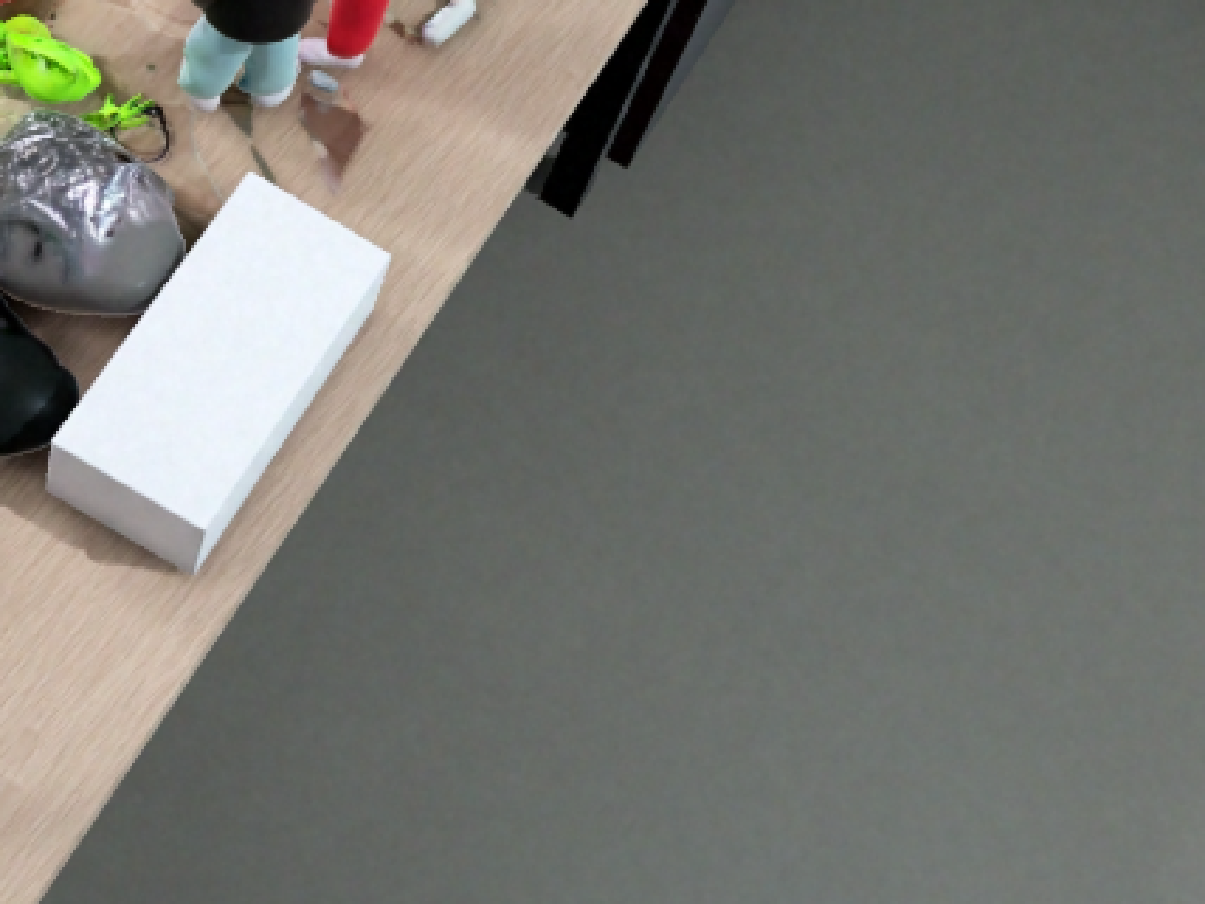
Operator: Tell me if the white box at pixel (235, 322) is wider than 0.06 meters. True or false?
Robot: True.
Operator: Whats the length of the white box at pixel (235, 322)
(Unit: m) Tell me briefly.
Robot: Around 0.23 meters, longest side.
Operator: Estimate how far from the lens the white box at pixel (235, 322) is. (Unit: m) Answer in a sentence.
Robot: Its depth is about 1.42 meters.
